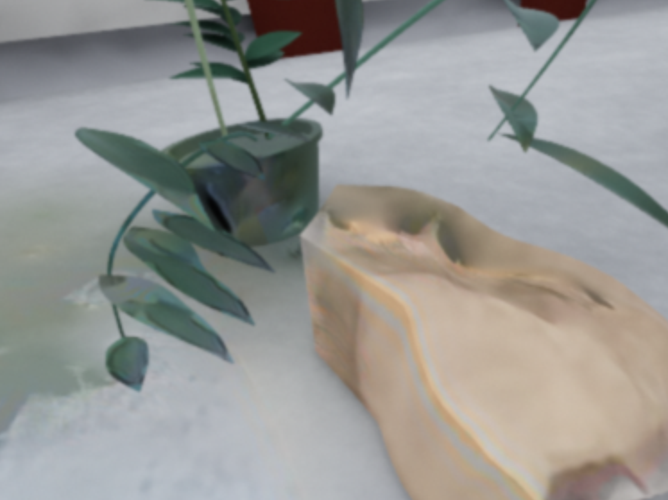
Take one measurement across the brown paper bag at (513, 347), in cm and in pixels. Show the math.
True size ≈ 26.2 cm
Opposite edges: (407, 492), (579, 260)
Size in the image = √((579 - 407)² + (492 - 260)²) = 289 px
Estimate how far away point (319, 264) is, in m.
0.326
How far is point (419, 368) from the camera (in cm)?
22.3
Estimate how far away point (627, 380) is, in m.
0.213
